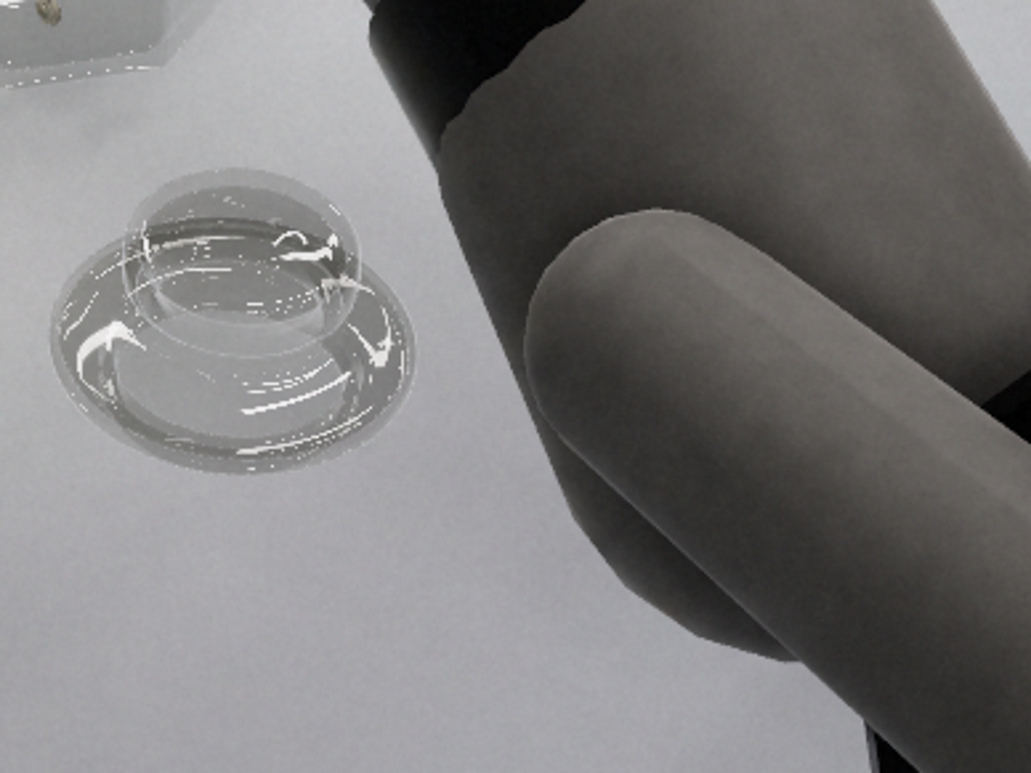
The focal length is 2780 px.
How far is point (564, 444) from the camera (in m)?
0.345
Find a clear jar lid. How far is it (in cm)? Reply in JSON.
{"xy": [213, 354], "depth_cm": 70.6}
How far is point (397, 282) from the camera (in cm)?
78.7
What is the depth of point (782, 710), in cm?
68.3
